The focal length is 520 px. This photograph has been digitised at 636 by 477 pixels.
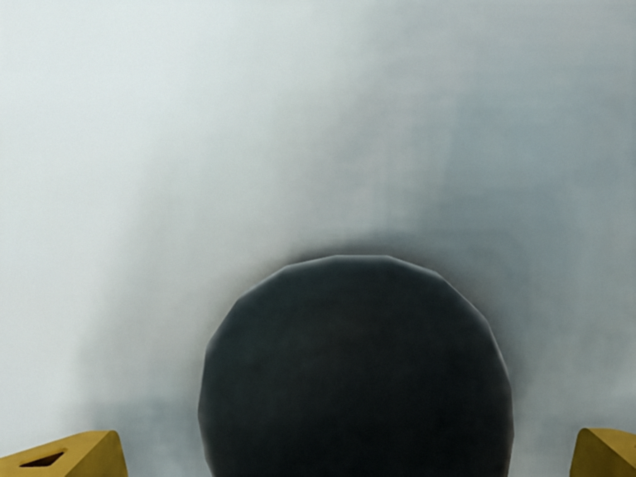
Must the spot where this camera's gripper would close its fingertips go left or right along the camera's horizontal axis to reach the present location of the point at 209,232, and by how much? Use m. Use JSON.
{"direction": "left", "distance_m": 0.023}

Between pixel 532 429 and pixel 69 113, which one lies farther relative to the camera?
pixel 532 429

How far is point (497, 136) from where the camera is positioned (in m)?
0.080

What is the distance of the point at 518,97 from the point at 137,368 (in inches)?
3.25

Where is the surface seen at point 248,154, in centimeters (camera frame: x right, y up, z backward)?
(-1.1, 1.3, -8.2)

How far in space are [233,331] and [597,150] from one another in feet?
0.203

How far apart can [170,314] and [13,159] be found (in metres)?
0.036

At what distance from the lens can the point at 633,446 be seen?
0.254ft

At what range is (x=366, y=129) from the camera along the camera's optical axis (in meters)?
0.080

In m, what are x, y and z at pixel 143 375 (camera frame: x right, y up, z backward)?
(-0.034, -0.027, -0.101)

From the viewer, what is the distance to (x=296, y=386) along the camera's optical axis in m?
0.068

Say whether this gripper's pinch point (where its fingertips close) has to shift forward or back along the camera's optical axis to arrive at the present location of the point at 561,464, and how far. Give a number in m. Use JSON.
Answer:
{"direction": "forward", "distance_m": 0.019}

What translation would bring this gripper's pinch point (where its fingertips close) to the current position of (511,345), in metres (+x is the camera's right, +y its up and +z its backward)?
(0.031, 0.016, -0.007)

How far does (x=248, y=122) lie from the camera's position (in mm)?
80

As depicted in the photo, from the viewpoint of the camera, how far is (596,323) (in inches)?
3.72

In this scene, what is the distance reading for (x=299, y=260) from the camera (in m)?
0.090

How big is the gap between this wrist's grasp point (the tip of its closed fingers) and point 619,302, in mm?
55

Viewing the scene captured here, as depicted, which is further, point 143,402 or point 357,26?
point 143,402

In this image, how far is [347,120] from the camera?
0.261ft

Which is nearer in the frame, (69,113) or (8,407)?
(69,113)

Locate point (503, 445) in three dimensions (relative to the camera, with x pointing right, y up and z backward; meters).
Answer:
(0.027, -0.030, -0.076)

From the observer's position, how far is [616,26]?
0.241 ft

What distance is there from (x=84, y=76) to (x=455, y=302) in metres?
0.063

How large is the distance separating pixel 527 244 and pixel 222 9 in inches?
2.40

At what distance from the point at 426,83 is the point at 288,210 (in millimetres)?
29
